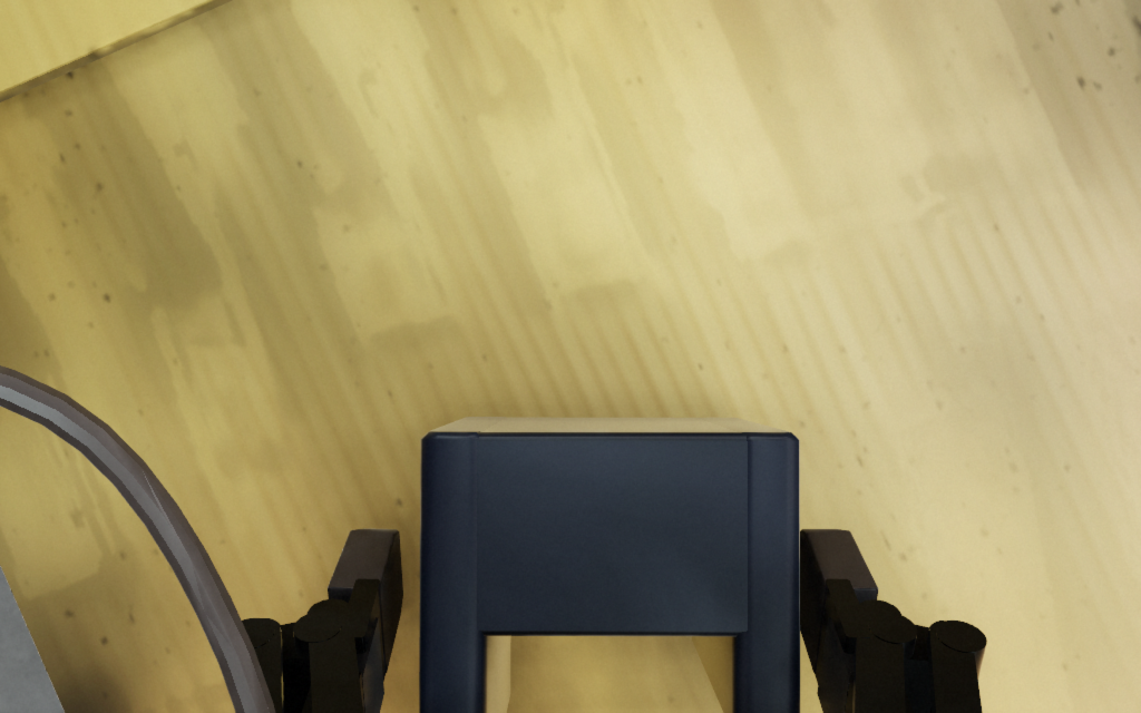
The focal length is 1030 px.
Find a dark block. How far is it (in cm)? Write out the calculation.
Location: (506, 486)
Edge pixels: (420, 564), (799, 564)
Apparent size = 799 - 420 = 379 px
True size: about 5.8 cm
Depth = focal length * true size / apparent size = 1030 * 5.8 / 379 = 15.8 cm
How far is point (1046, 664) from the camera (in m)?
0.218
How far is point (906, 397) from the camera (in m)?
0.219
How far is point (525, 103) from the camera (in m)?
0.221
